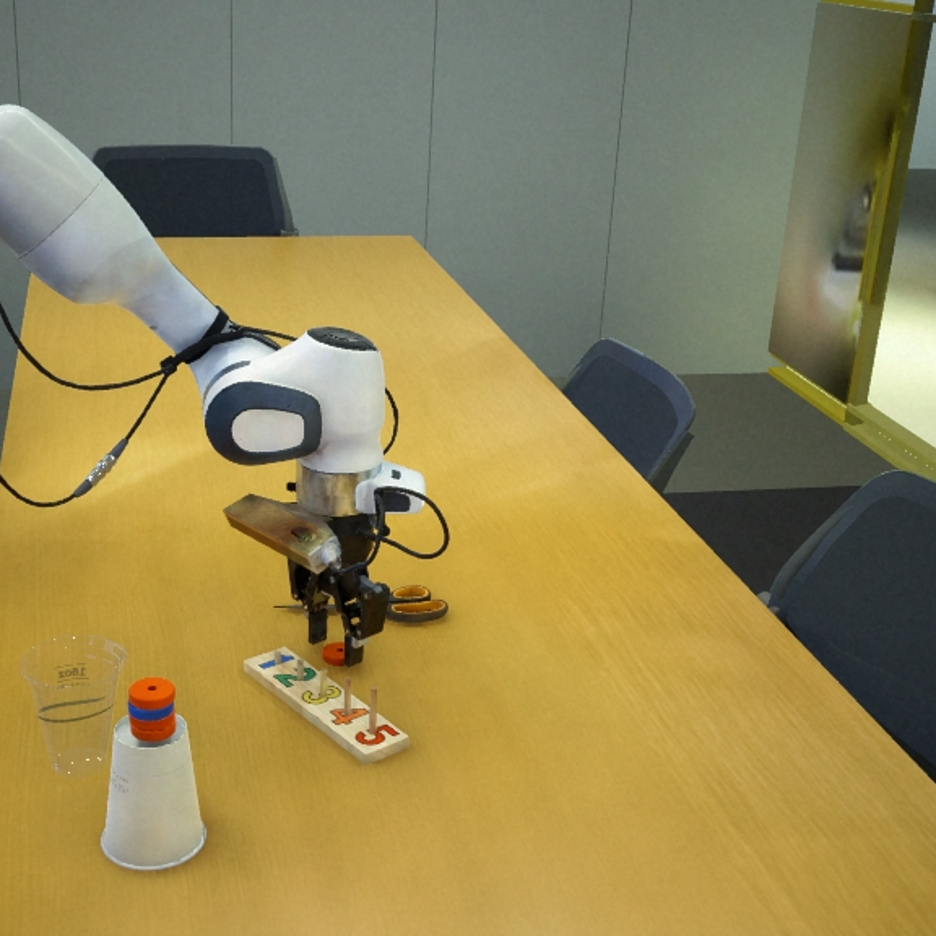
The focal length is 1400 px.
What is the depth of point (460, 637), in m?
1.557
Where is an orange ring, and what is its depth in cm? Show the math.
Pixel: (147, 699)
Edge pixels: (128, 693), (175, 693)
Size in the image = 175 - 128 = 47 px
Real size ≈ 3.8 cm
Distance = focal length · real size / size in the image = 1400 · 3.8 / 47 = 113.2 cm
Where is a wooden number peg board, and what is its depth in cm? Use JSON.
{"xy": [363, 720], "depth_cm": 136.5}
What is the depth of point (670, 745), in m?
1.371
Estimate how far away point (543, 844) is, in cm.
121.6
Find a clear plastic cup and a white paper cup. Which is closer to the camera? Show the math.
Clear plastic cup: pixel (90, 663), depth ≈ 130.5 cm
White paper cup: pixel (161, 784), depth ≈ 114.4 cm
Comparison: 114.4 < 130.5
Closer to the camera: white paper cup
